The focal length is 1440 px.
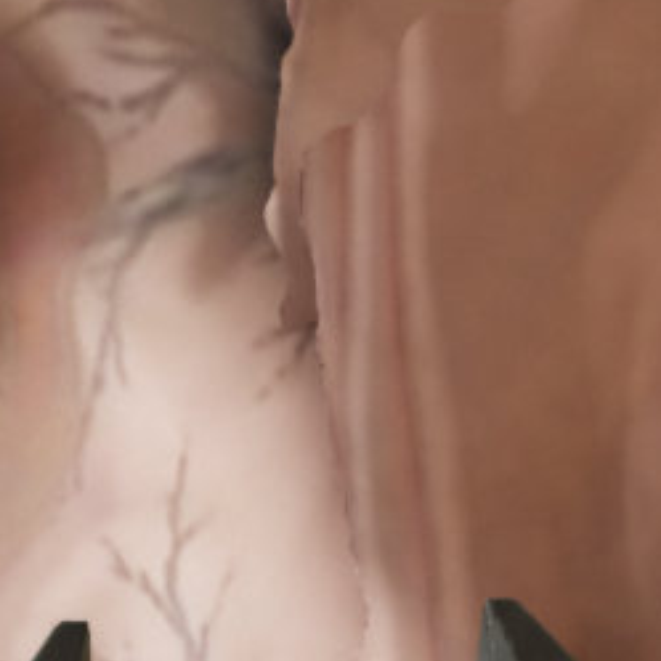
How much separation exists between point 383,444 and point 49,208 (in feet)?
0.212

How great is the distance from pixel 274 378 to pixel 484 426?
3.5 centimetres

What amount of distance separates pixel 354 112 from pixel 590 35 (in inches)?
1.49

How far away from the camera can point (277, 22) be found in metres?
0.220

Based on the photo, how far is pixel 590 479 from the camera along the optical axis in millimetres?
248

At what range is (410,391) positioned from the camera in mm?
227

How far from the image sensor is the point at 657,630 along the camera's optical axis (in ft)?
0.877

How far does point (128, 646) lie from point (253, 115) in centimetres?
9.6

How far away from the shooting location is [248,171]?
22.7cm

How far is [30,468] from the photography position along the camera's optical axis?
0.240m

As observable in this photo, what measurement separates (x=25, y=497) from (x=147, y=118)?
0.068m

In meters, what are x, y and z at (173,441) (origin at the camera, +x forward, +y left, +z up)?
(0.242, 0.026, -0.019)

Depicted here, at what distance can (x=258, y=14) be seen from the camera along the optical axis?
219 millimetres

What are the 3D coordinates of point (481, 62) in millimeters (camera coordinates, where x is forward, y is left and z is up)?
(214, -22, 40)

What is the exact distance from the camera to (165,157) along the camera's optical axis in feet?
0.737

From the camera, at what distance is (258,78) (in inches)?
8.73

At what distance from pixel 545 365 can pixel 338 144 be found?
5.1cm

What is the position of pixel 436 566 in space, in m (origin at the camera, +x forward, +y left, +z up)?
(0.237, -0.017, -0.038)
